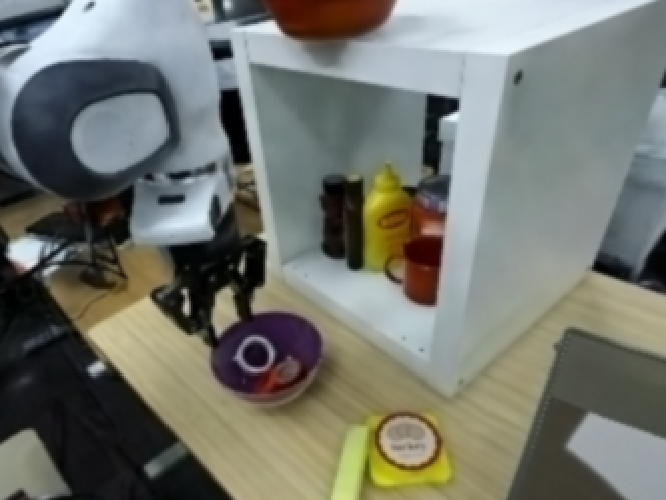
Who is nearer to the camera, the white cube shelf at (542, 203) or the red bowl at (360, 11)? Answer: the red bowl
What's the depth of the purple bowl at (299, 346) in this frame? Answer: 64.7 cm
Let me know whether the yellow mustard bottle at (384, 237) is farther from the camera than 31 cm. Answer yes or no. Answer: yes
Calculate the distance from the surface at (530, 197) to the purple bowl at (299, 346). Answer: 36.2 cm
